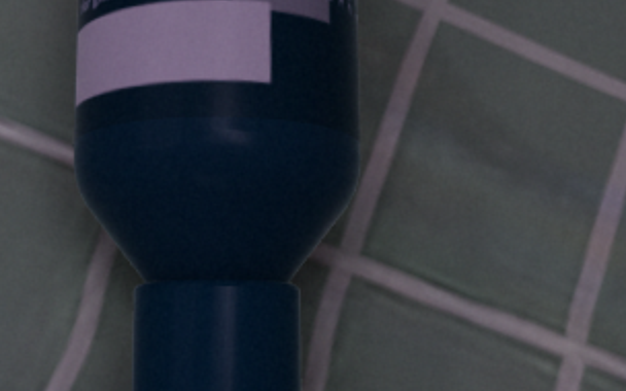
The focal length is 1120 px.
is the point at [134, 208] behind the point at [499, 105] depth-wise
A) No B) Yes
A
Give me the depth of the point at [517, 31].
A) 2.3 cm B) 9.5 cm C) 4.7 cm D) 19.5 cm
D
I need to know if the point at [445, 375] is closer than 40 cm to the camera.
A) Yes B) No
A
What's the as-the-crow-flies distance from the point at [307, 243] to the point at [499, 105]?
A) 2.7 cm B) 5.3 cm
B
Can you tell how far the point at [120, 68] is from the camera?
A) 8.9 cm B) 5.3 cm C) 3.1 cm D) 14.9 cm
D
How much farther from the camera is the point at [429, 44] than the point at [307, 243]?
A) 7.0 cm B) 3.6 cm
B
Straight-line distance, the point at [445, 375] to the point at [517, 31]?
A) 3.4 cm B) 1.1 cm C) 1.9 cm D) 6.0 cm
D
